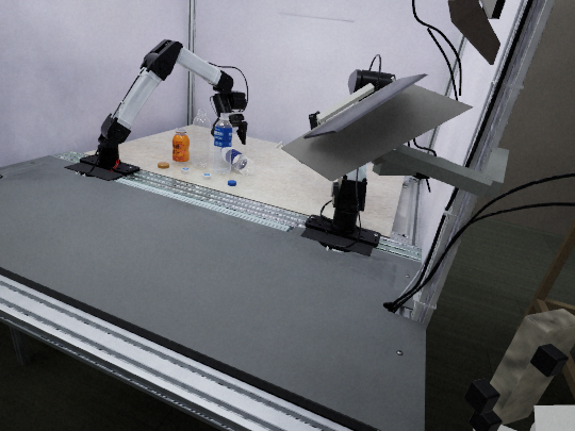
[request] Not the pixel distance, the real one: how far is the orange bottle at (182,136) from pixel (229,129)? Roughly is fine.
[reply] approximately 0.2 metres
[request] How far are the clear bottle at (242,162) and pixel (38,154) from each other? Roughly is fine.
[reply] approximately 0.7 metres
[request] How much further away from here is the orange bottle at (182,136) than pixel (382,233)? Roughly is fine.
[reply] approximately 0.3 metres
[request] Distance of pixel (101,115) from the lens? Roughly is fine.
[reply] approximately 1.4 metres
[request] Give me the range from the camera to pixel (321,94). Roughly is fine.
[reply] approximately 1.6 metres
[request] Could you work out the distance between pixel (382,233) and pixel (101,115)? Roughly is fine.
[reply] approximately 1.1 metres
[request] For this image, is the clear bottle at (242,162) less than 3 metres away from the camera?
[reply] yes
